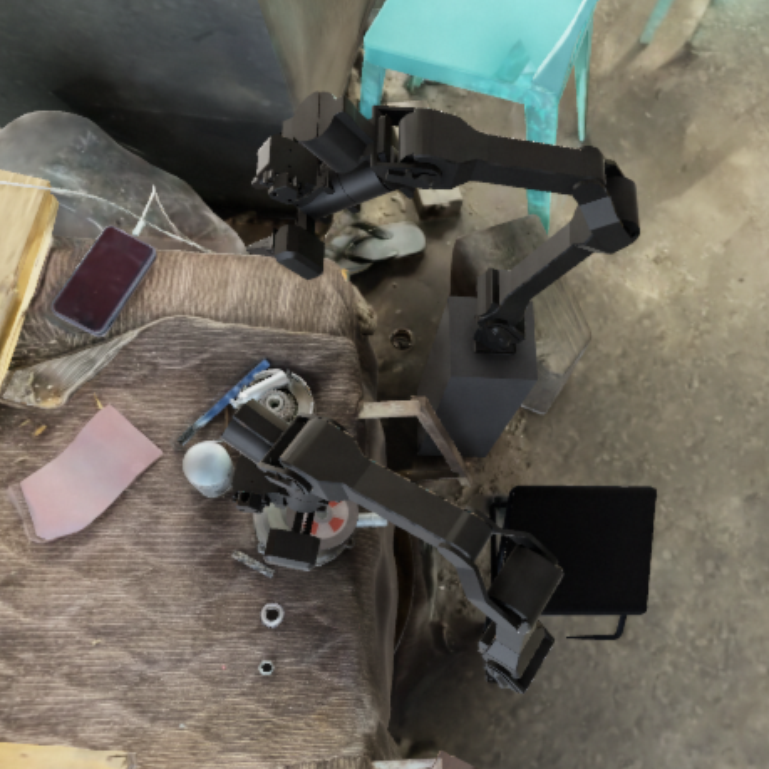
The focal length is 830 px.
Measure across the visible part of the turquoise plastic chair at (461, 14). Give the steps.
Physical size: about 41.4 cm
Edge pixels: (383, 4), (592, 33)
Size in pixels = sqrt((592 - 383)^2 + (33 - 4)^2) = 211 px
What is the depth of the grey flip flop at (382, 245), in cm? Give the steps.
Physical size: about 21.6 cm
Edge pixels: (325, 237), (423, 252)
Size in pixels = sqrt((423 - 325)^2 + (252 - 237)^2) = 99 px
Distance from the camera = focal length * physical size / size in pixels = 830 * 21.6 / 99 = 181.1 cm
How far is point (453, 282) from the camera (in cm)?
170.9
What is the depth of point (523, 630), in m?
0.82
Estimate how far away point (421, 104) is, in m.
1.93
